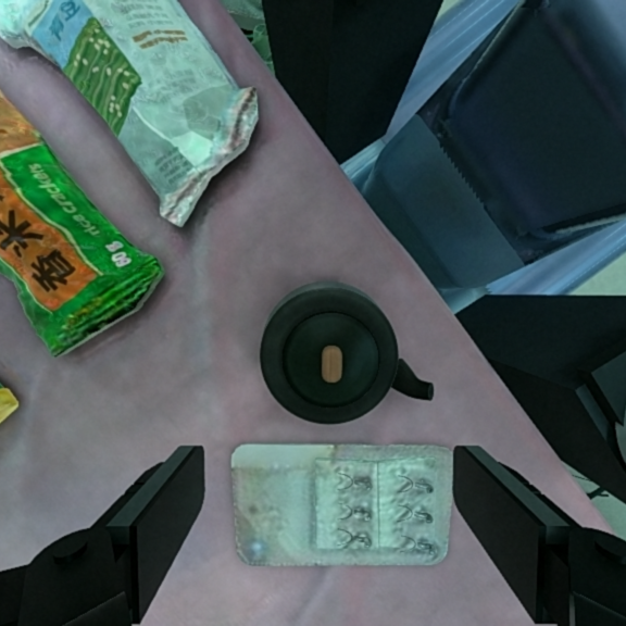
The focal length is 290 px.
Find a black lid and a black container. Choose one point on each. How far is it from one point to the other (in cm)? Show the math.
Black lid: pixel (332, 347), depth ≈ 16.3 cm
Black container: pixel (291, 314), depth ≈ 17.7 cm
Gap in the image plane ≈ 3.0 cm
Depth gap = 17.7 - 16.3 = 1.4 cm
Total distance = sqrt(gap in the image plane^2 + depth gap^2) = sqrt(3.0^2 + 1.4^2) = 3.3 cm
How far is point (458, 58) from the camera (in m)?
0.550
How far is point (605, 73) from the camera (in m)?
0.203
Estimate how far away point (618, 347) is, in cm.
22.8
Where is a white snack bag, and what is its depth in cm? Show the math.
Pixel: (180, 151)
Opposite edges: (91, 103), (187, 16)
Span in pixels = sqrt((187 - 91)^2 + (103 - 16)^2) = 130 px
Actual span ≈ 9.4 cm
Depth = focal length * actual span / span in pixels = 290 * 9.4 / 130 = 21.0 cm
